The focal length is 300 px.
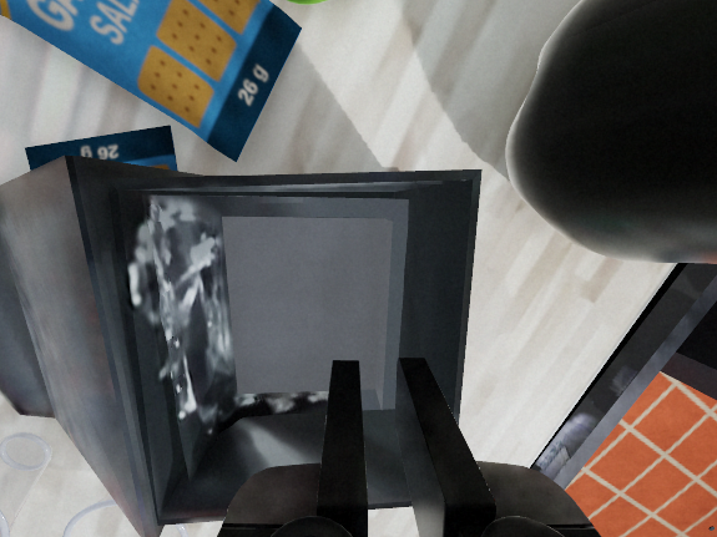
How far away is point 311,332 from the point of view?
0.109 meters

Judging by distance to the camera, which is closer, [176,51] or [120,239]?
[120,239]

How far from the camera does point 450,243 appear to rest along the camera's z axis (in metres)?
0.082

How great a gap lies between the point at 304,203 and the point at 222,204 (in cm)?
2.7

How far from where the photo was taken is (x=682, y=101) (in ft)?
0.228

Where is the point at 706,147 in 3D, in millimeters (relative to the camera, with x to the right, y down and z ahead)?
(75, -26, 68)

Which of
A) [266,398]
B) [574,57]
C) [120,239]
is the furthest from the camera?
[266,398]

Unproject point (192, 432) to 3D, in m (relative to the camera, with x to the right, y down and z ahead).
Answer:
(-0.054, 0.053, 0.092)

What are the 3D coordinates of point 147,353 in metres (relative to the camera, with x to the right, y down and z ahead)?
(-0.057, 0.023, 0.077)

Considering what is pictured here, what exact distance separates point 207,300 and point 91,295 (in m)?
0.034

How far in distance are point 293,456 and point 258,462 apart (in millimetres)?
12

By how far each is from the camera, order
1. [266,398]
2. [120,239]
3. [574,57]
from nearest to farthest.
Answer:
1. [120,239]
2. [574,57]
3. [266,398]

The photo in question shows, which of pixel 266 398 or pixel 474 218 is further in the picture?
pixel 266 398

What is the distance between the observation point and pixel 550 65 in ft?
0.329

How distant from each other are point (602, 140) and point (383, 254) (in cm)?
7.0

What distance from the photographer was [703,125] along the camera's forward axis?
0.067 m

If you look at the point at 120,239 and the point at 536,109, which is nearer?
the point at 120,239

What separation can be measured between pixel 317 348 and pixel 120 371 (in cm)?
6.0

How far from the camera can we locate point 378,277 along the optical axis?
0.353 feet

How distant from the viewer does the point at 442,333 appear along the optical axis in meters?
0.090

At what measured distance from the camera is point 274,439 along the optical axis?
0.114 metres

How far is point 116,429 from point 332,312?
0.070m

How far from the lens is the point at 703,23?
0.066m
